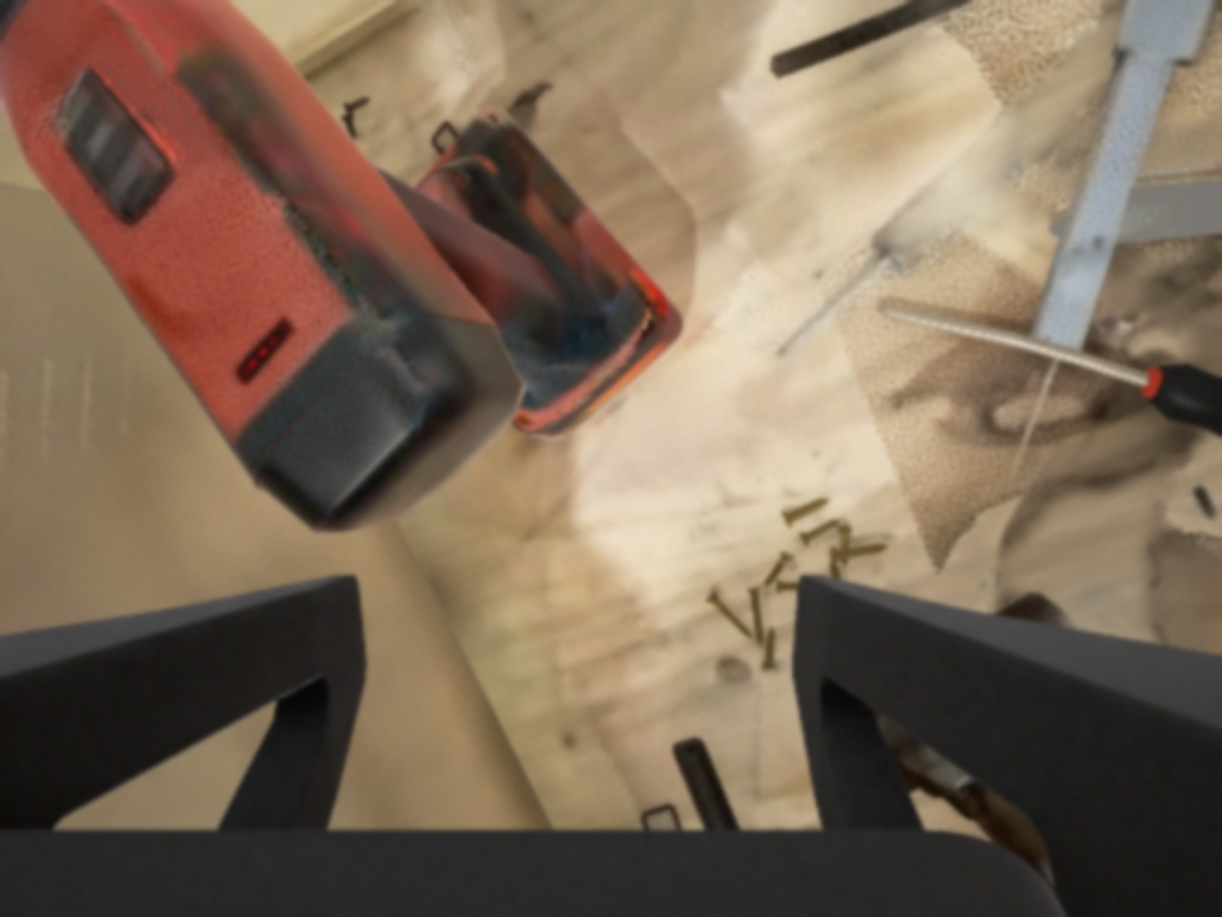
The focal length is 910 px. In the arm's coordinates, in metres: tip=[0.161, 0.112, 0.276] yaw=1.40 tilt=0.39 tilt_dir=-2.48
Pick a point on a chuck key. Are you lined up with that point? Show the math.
Chuck key: pixel (795, 56)
Going straight down, the gripper lands at: (790, 461)
Error right in the image ≈ -0.001 m
Error up in the image ≈ 0.156 m
Image right, in the arm's axes = (cos(yaw), sin(yaw)) = (cos(1.40), sin(1.40)) = (0.170, 0.985)
Image up, in the arm's axes = (-sin(yaw), cos(yaw)) = (-0.985, 0.170)
Move = error right × image right + error up × image up = -0.001 × (0.170, 0.985) + 0.156 × (-0.985, 0.170) = (-0.154, 0.026) m
New position = tip + move = (0.161, 0.112) + (-0.154, 0.026) = (0.007, 0.138) m
Length of the move = √((-0.154)² + 0.026²) = 0.156 m
Lined up (within 0.02 m)? 0.156 ≥ 0.02, so no
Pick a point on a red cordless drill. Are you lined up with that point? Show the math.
Red cordless drill: pixel (139, 125)
Going straight down, the gripper lands at: (790, 461)
Error right in the image ≈ -0.098 m
Error up in the image ≈ 0.078 m
Image right, in the arm's axes = (cos(yaw), sin(yaw)) = (cos(1.40), sin(1.40)) = (0.170, 0.985)
Image up, in the arm's axes = (-sin(yaw), cos(yaw)) = (-0.985, 0.170)
Move = error right × image right + error up × image up = -0.098 × (0.170, 0.985) + 0.078 × (-0.985, 0.170) = (-0.093, -0.083) m
New position = tip + move = (0.161, 0.112) + (-0.093, -0.083) = (0.068, 0.029) m
Length of the move = √((-0.093)² + (-0.083)²) = 0.125 m
Lined up (within 0.02 m)? 0.125 ≥ 0.02, so no
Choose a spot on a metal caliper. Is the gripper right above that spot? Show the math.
Metal caliper: pixel (1115, 130)
Going straight down, the gripper lands at: (790, 461)
Error right in the image ≈ 0.110 m
Error up in the image ≈ 0.119 m
Image right, in the arm's axes = (cos(yaw), sin(yaw)) = (cos(1.40), sin(1.40)) = (0.170, 0.985)
Image up, in the arm's axes = (-sin(yaw), cos(yaw)) = (-0.985, 0.170)
Move = error right × image right + error up × image up = 0.110 × (0.170, 0.985) + 0.119 × (-0.985, 0.170) = (-0.099, 0.129) m
New position = tip + move = (0.161, 0.112) + (-0.099, 0.129) = (0.062, 0.241) m
Length of the move = √((-0.099)² + 0.129²) = 0.163 m
Lined up (within 0.02 m)? 0.163 ≥ 0.02, so no
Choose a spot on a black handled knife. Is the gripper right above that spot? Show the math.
Black handled knife: pixel (1182, 201)
Going straight down, the gripper lands at: (790, 461)
Error right in the image ≈ 0.132 m
Error up in the image ≈ 0.094 m
Image right, in the arm's axes = (cos(yaw), sin(yaw)) = (cos(1.40), sin(1.40)) = (0.170, 0.985)
Image up, in the arm's axes = (-sin(yaw), cos(yaw)) = (-0.985, 0.170)
Move = error right × image right + error up × image up = 0.132 × (0.170, 0.985) + 0.094 × (-0.985, 0.170) = (-0.070, 0.146) m
New position = tip + move = (0.161, 0.112) + (-0.070, 0.146) = (0.091, 0.258) m
Length of the move = √((-0.070)² + 0.146²) = 0.162 m
Lined up (within 0.02 m)? 0.162 ≥ 0.02, so no
